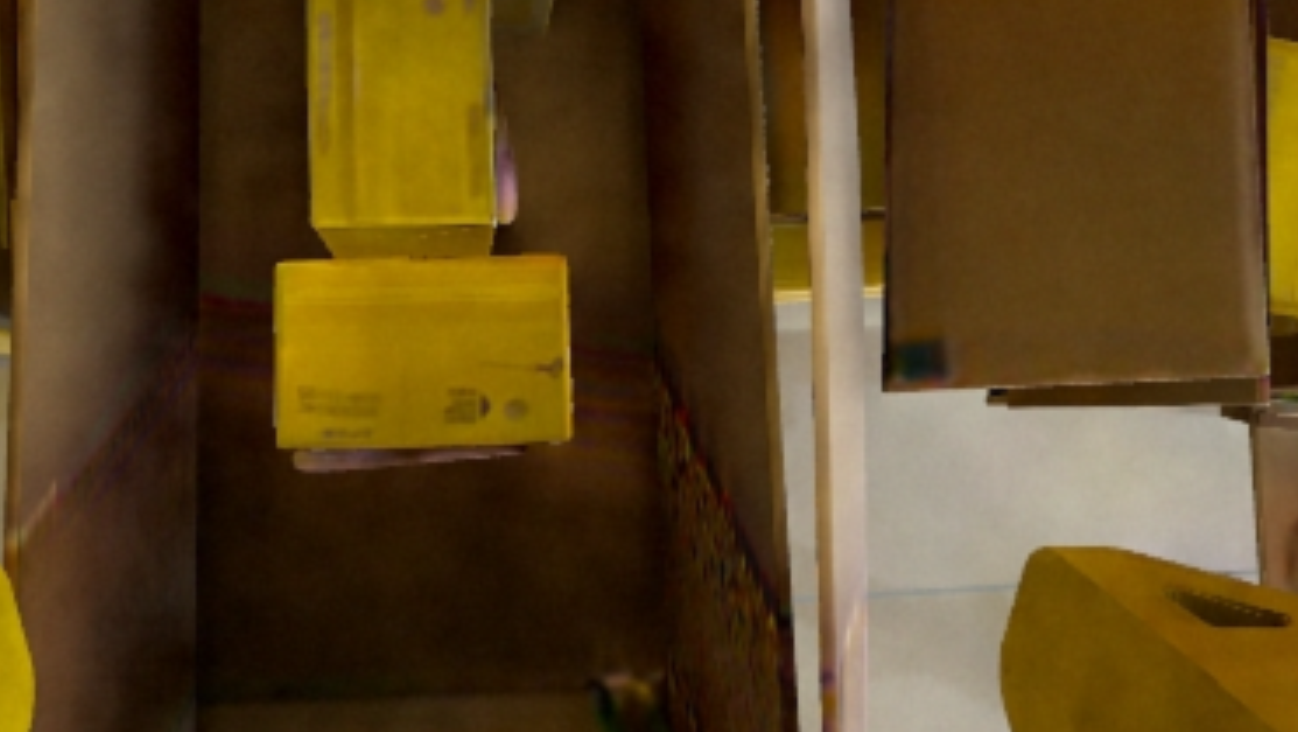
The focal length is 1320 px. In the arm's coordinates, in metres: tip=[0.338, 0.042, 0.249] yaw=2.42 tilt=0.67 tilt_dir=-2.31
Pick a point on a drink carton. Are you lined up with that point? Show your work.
Drink carton: pixel (390, 57)
Where the gripper would land if lowered straight down: (474, 471)
Error right in the image ≈ -0.019 m
Error up in the image ≈ 0.095 m
Image right, in the arm's axes = (cos(yaw), sin(yaw)) = (cos(2.42), sin(2.42)) = (-0.751, 0.661)
Image up, in the arm's axes = (-sin(yaw), cos(yaw)) = (-0.661, -0.751)
Move = error right * image right + error up * image up = -0.019 * (-0.751, 0.661) + 0.095 * (-0.661, -0.751) = (-0.049, -0.084) m
Target = tip + move = (0.338, 0.042) + (-0.049, -0.084) = (0.289, -0.042) m
Distance to move = sqrt((-0.049)^2 + (-0.084)^2) = 0.097 m
Lined up (within 0.02 m)? 0.097 >= 0.02, so no
